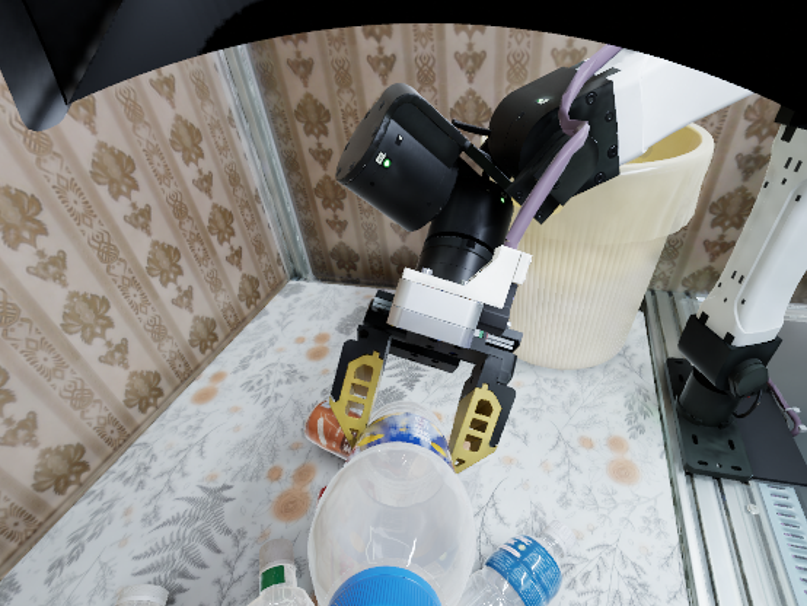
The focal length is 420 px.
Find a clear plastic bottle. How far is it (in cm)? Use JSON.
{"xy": [398, 478], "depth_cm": 14.0}
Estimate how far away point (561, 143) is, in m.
0.24
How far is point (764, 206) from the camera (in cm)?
37.6
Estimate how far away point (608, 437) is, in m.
0.55
